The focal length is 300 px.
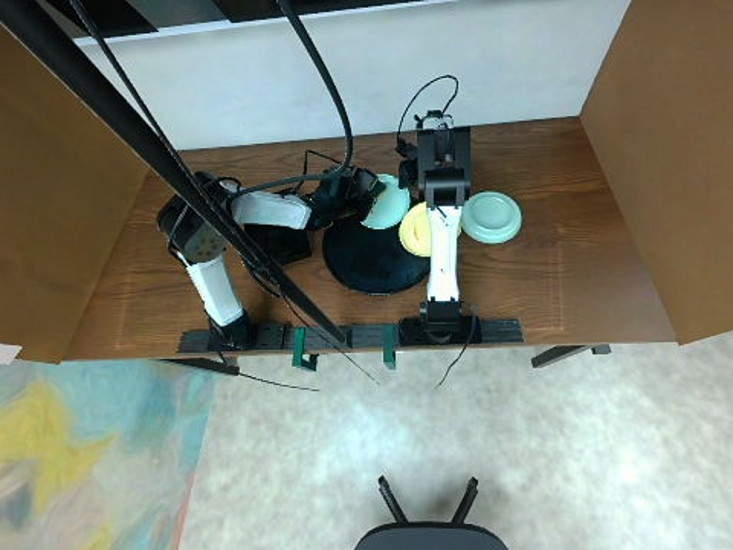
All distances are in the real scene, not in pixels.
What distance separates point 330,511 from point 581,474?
3.431ft

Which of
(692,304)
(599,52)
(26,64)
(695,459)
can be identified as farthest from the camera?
(695,459)

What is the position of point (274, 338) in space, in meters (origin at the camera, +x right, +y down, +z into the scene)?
(-0.228, 0.162, 0.796)

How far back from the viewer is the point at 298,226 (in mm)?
658

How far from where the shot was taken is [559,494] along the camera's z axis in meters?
1.133

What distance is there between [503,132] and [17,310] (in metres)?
1.504

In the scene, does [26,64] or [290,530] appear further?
[290,530]

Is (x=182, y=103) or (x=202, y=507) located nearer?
(x=182, y=103)

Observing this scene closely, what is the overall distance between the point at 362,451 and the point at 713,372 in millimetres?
1613

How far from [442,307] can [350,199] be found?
371 millimetres

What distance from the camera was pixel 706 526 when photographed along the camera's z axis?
1005mm

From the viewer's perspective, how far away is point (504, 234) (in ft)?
2.715

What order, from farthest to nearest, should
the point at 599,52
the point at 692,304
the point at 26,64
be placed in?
the point at 26,64 → the point at 599,52 → the point at 692,304

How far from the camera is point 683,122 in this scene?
588 millimetres

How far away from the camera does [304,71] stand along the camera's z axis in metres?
0.936

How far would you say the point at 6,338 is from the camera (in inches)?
32.45

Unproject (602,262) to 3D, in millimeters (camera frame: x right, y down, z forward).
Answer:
(657, -37, 764)

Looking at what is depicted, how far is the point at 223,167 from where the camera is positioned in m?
1.171

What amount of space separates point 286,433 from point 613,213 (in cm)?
155.4

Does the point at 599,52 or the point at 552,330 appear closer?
the point at 552,330

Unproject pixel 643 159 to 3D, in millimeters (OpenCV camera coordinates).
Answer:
(726, -301, 709)

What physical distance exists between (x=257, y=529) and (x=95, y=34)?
1.660m

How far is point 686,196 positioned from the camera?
0.595 metres
